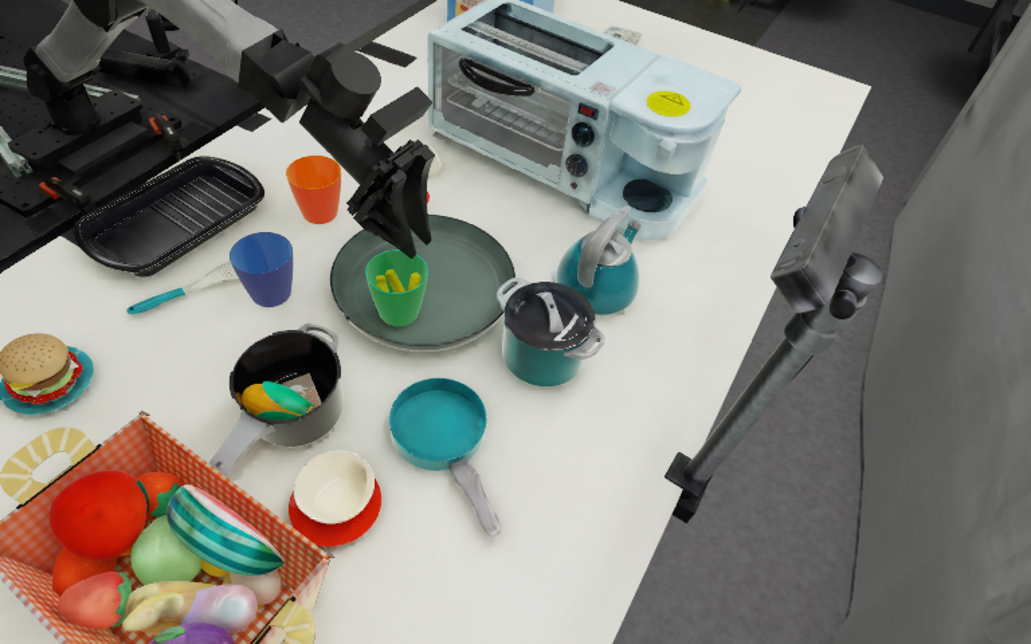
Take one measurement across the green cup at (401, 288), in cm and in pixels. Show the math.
Real size ≈ 7.8 cm
Edge pixels: (368, 280), (424, 294)
Size in the image = sqrt((424 - 368)^2 + (294 - 280)^2) = 58 px
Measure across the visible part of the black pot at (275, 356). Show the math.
Real size ≈ 12.3 cm
Edge pixels: (252, 344), (292, 446)
Size in the image = sqrt((292 - 252)^2 + (446 - 344)^2) = 110 px
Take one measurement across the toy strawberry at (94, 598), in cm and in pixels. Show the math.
Real size ≈ 4.3 cm
Edge pixels: (94, 575), (94, 627)
Size in the image = 627 - 575 = 52 px
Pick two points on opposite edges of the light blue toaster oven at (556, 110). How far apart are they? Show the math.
Real size ≈ 46.1 cm
Edge pixels: (428, 63), (707, 167)
Size in the image = sqrt((707 - 428)^2 + (167 - 63)^2) = 298 px
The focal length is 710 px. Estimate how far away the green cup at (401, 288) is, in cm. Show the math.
Distance = focal length * real size / size in the image = 710 * 7.8 / 58 = 95.5 cm
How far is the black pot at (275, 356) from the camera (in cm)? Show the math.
Distance = focal length * real size / size in the image = 710 * 12.3 / 110 = 79.4 cm
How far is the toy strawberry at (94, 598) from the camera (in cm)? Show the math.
Distance = focal length * real size / size in the image = 710 * 4.3 / 52 = 58.7 cm
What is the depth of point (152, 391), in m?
0.844
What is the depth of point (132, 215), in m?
1.034
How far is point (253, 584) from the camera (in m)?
0.655
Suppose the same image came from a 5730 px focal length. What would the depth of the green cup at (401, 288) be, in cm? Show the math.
Distance = focal length * real size / size in the image = 5730 * 7.8 / 58 = 770.6 cm
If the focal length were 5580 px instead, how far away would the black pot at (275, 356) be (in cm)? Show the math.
Distance = focal length * real size / size in the image = 5580 * 12.3 / 110 = 623.9 cm
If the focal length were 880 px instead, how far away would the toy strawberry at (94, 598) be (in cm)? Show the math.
Distance = focal length * real size / size in the image = 880 * 4.3 / 52 = 72.8 cm
